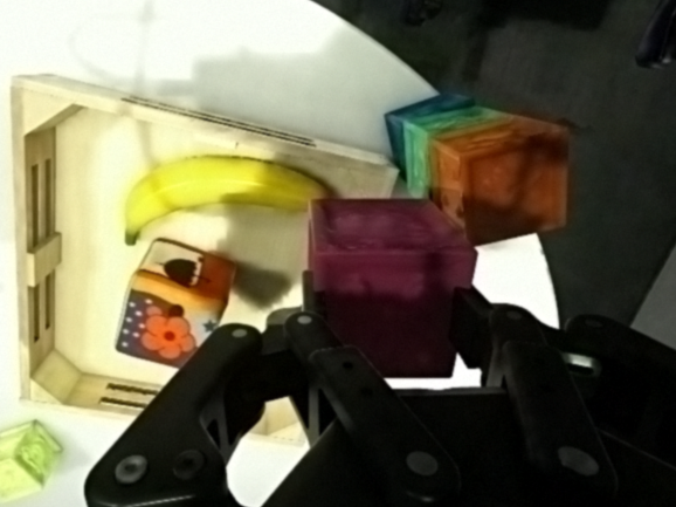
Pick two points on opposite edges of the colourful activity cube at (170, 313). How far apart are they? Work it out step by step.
True size ≈ 10.6 cm
Opposite edges: (153, 362), (195, 247)
Size in the image = √((195 − 153)² + (362 − 247)²) = 122 px
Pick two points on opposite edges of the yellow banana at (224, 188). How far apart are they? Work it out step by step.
True size ≈ 14.9 cm
Opposite edges: (125, 208), (301, 174)
Size in the image = √((301 − 125)² + (208 − 174)²) = 179 px
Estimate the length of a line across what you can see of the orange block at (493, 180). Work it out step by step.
True size ≈ 7.5 cm
Opposite edges: (432, 194), (568, 164)
Size in the image = √((568 − 432)² + (194 − 164)²) = 139 px
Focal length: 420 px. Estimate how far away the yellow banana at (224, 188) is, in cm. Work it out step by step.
Distance from the camera = focal length × true size / size in the image = 420 × 14.9 / 179 = 35.0 cm
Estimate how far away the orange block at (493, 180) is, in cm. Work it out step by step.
Distance from the camera = focal length × true size / size in the image = 420 × 7.5 / 139 = 22.7 cm
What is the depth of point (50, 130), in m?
0.34
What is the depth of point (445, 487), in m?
0.07
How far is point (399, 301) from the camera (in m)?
0.15
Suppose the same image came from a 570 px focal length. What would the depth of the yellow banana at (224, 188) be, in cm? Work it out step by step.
Distance from the camera = focal length × true size / size in the image = 570 × 14.9 / 179 = 47.4 cm
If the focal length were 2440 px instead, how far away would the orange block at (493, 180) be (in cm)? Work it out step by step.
Distance from the camera = focal length × true size / size in the image = 2440 × 7.5 / 139 = 131.7 cm
